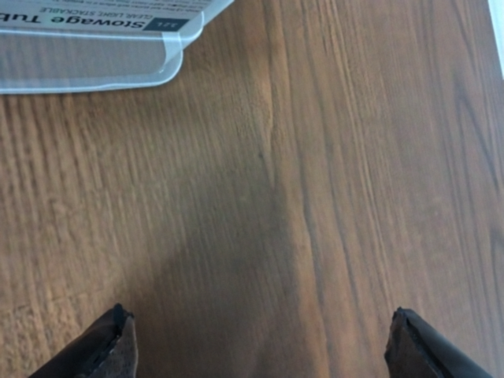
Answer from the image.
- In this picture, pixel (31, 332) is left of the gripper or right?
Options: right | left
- left
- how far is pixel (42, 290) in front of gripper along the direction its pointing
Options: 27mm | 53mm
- 53mm
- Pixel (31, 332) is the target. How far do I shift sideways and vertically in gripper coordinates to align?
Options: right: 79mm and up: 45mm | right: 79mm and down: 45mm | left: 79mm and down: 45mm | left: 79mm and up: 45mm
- left: 79mm and down: 45mm
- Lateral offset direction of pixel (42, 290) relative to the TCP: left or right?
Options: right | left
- left
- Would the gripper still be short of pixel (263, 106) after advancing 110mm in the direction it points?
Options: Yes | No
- Yes
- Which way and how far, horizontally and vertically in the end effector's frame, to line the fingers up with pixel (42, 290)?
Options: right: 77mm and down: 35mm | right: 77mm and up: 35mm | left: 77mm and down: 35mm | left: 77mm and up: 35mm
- left: 77mm and down: 35mm
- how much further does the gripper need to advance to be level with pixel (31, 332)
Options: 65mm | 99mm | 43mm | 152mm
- 43mm
